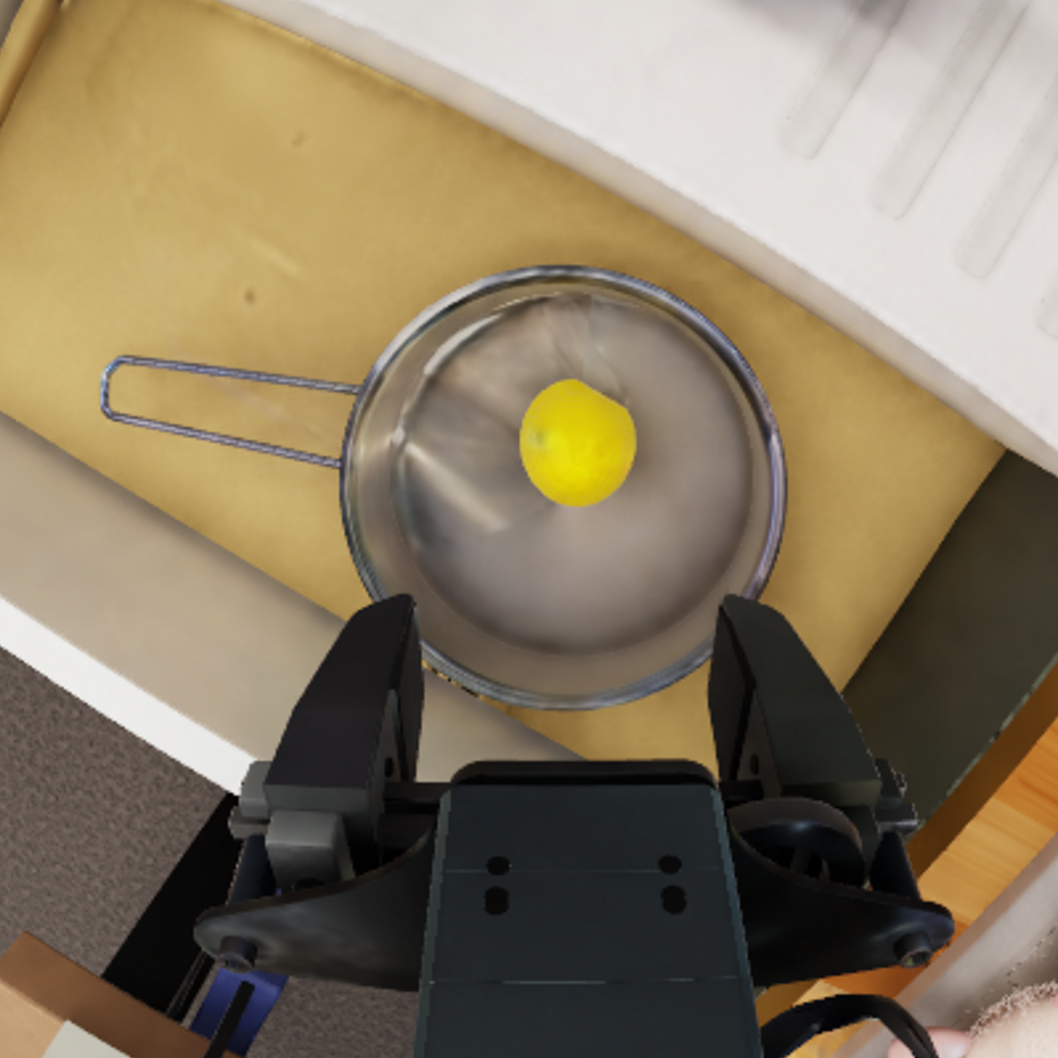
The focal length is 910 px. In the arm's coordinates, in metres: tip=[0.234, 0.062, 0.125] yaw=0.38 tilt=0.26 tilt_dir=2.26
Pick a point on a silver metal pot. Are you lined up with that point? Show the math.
Silver metal pot: at (579, 645)
Where the gripper would land: (591, 513)
Offset right in the image ≈ -0.003 m
Offset up in the image ≈ -0.037 m
Image right, in the arm's axes = (cos(yaw), sin(yaw)) = (cos(0.38), sin(0.38)) = (0.929, 0.371)
Image up, in the arm's axes = (-sin(yaw), cos(yaw)) = (-0.371, 0.929)
Move = offset right * image right + offset up * image up = -0.003 * (0.929, 0.371) + (-0.037) * (-0.371, 0.929) = (0.011, -0.035) m
Target = tip + move = (0.234, 0.062) + (0.011, -0.035) = (0.245, 0.027) m
Distance to move = sqrt(0.011^2 + (-0.035)^2) = 0.037 m
Lined up (within 0.02 m)? 0.037 >= 0.02, so no
